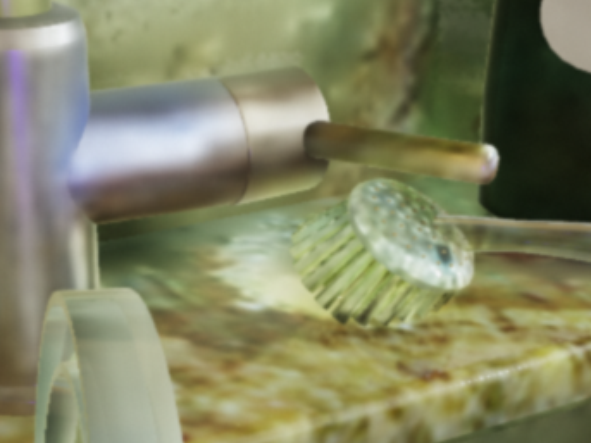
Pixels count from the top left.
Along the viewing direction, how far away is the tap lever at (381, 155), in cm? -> approx. 37.4 cm
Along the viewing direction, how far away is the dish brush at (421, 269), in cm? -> approx. 41.7 cm
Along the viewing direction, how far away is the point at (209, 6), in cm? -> approx. 48.4 cm
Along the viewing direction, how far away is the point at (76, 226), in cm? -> approx. 36.0 cm
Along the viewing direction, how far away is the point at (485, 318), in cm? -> approx. 43.2 cm
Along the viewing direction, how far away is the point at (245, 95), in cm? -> approx. 37.9 cm
